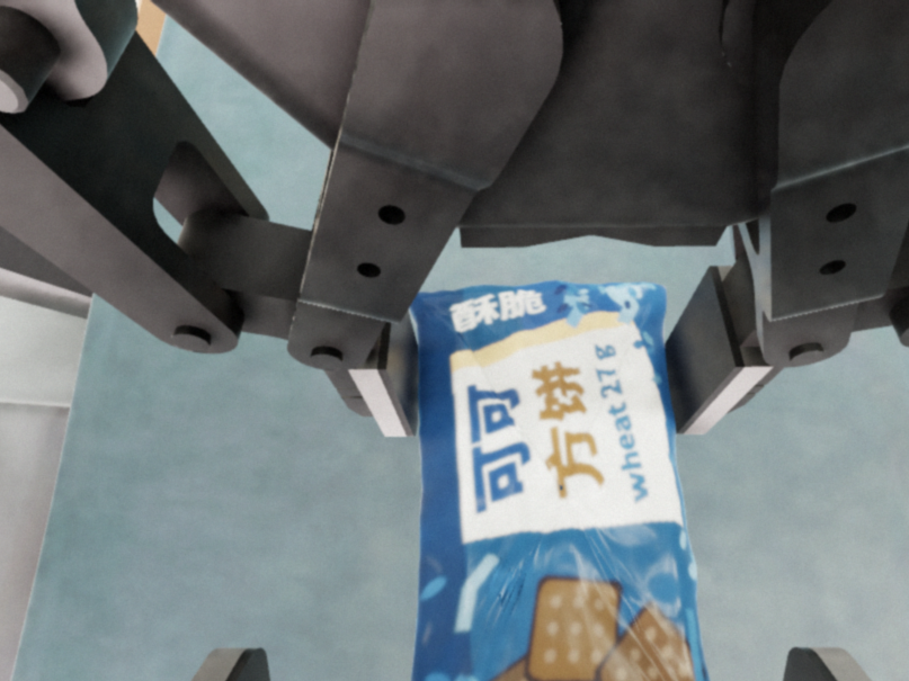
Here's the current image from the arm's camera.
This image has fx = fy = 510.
Robot, how far forward along the gripper's pointing direction is the surface at 807,619 from your fingertips? No need to be exact. Spell it out.
Ten centimetres
Measure the gap from the fingertips to the surface at 883,509. No need to be exact. Spell it out.
Twenty-one centimetres
How far across, left or right, is the surface at 807,619 from the jaws? No need to be exact. Spell it out.
Twelve centimetres to the right
